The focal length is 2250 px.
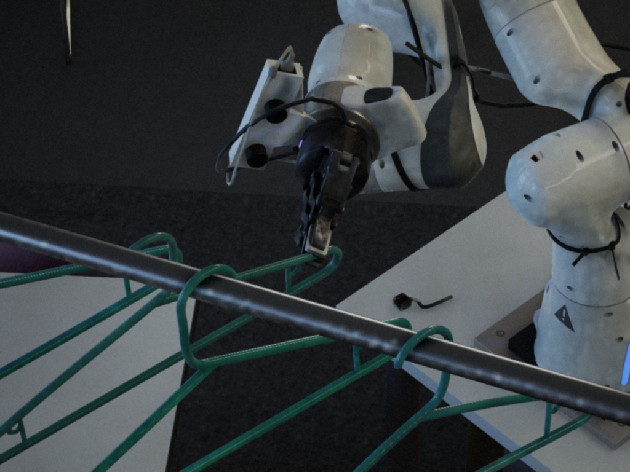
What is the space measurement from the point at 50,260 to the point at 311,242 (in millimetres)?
1060

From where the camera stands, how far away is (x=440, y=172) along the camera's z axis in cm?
237.4

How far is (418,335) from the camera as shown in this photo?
1.791 metres

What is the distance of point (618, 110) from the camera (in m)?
2.658

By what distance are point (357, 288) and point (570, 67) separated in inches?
58.90

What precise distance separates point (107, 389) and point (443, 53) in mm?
751

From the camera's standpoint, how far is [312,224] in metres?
2.191

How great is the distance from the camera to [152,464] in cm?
284.4

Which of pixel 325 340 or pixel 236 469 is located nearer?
pixel 325 340

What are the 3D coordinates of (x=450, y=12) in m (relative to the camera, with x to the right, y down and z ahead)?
(0.150, -0.248, 2.495)

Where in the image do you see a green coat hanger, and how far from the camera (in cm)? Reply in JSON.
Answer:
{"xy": [132, 321], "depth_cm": 205.4}

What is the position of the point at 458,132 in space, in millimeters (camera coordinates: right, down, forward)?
(151, -109, 2364)

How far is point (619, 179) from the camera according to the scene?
8.637 feet

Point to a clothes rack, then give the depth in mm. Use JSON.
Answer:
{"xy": [426, 348], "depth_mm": 1794}

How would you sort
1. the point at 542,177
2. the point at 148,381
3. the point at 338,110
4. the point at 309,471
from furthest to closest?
the point at 309,471 > the point at 148,381 > the point at 542,177 > the point at 338,110

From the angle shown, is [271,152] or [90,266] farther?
[271,152]

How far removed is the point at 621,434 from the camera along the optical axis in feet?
9.303

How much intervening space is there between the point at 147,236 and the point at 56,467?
94.2 centimetres

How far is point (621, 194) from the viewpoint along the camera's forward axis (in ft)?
8.683
